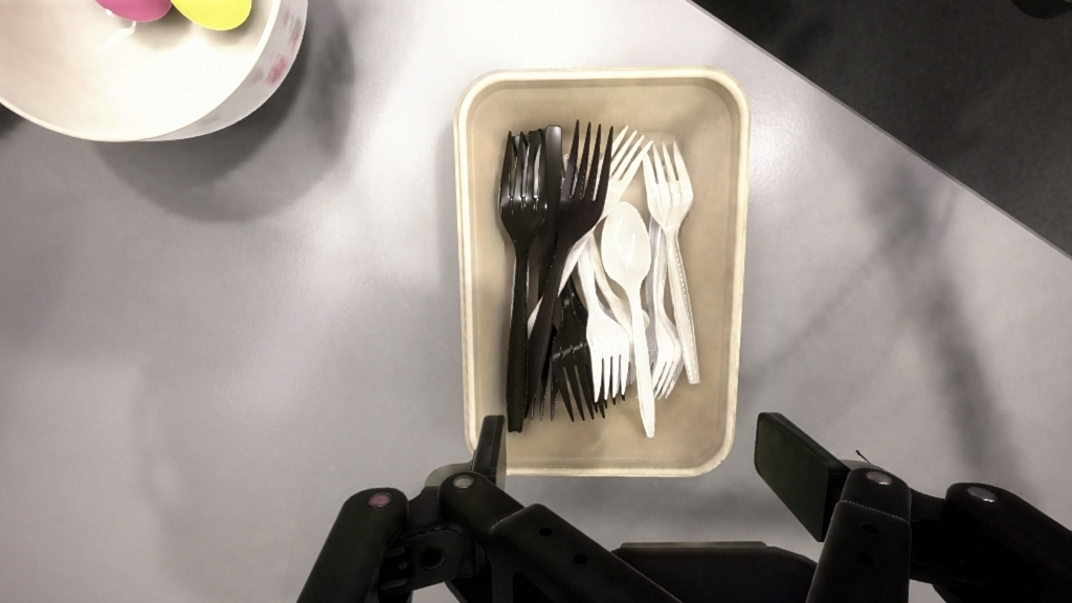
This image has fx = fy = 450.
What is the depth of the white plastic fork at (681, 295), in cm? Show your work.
Physical size ≈ 14.5 cm
Endpoints: (663, 142), (692, 383)
Size in pixels = √((692 − 663)² + (383 − 142)²) = 243 px
Depth = focal length × physical size ÷ size in pixels = 450 × 14.5 ÷ 243 = 26.9 cm
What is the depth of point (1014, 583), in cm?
9.9
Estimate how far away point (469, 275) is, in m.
0.239
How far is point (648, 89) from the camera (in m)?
0.234
